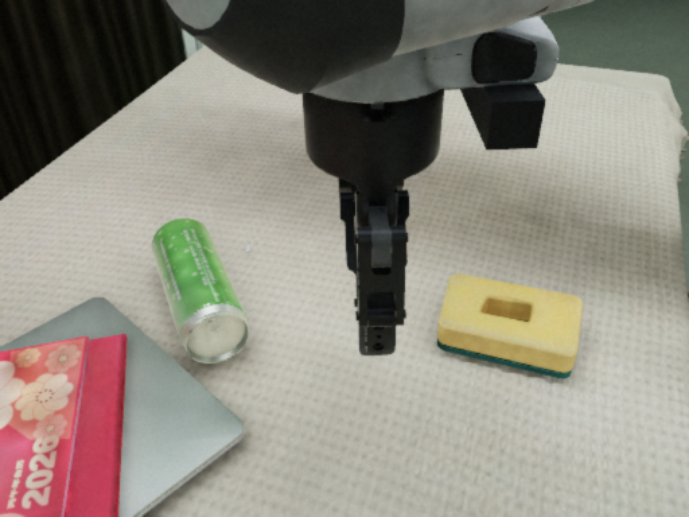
At what distance from the camera does the yellow block at 468,322 appear (inches)? Answer in a sentence.

The depth of the yellow block at 468,322 is 20.5 in.

distance from the yellow block at 468,322 to the gray laptop at 193,428 (inches)? Answer in a sentence.

The 3D distance between the yellow block at 468,322 and the gray laptop at 193,428 comes to 9.0 in.

What's the camera's distance to the gray laptop at 193,428 (inches)? Answer in a sentence.

The gray laptop at 193,428 appears at a camera distance of 18.3 in.

Please tell me the depth of the spot at pixel 245,92 as seen from the camera. Use inches. Answer in a sentence.

The estimated depth of the spot at pixel 245,92 from the camera is 37.3 in.

How much farther than the spot at pixel 217,378 is the spot at pixel 508,251 from the camera (inches)? Answer in a sentence.

Along the optical axis, the spot at pixel 508,251 is offset behind the spot at pixel 217,378 by 4.7 in.

Any idea how far the spot at pixel 528,260 is from the green drink can at 205,318 (inches)? Answer in a sentence.

The vector from the spot at pixel 528,260 to the green drink can at 205,318 has a length of 12.5 in.

Need depth of the green drink can at 205,318 from the camera. Use inches. Answer in a sentence.

The green drink can at 205,318 sits 19.5 in from the camera.

